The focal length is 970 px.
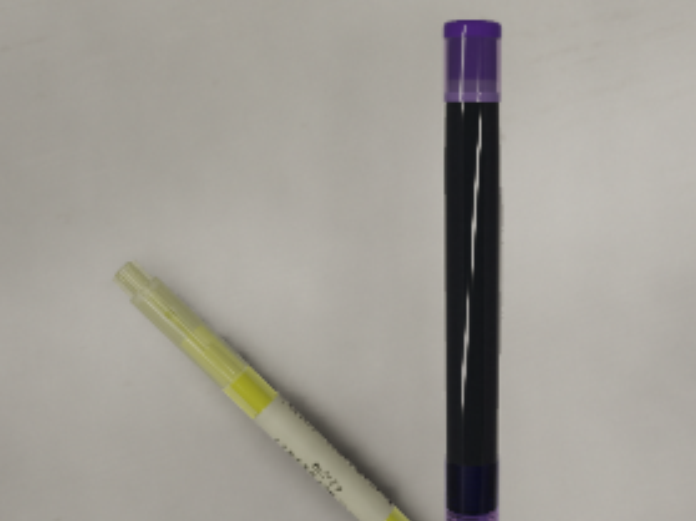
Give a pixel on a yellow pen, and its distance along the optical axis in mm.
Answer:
(343, 489), 274 mm

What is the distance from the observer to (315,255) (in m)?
0.274

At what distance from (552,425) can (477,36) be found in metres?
0.147

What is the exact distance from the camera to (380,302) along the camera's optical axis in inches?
10.77

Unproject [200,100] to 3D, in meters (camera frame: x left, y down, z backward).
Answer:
(0.038, -0.042, -0.271)

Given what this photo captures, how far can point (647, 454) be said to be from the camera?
0.271m

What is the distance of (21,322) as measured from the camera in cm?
28.8

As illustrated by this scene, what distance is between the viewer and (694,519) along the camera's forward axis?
0.272m

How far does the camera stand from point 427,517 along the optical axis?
0.283 metres

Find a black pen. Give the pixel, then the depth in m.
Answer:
(465,108), 0.160 m

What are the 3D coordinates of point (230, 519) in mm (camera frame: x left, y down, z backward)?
(35, 78, -291)

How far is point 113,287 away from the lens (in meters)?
0.283

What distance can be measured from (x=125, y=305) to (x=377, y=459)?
8.4 cm

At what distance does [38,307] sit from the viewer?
287mm
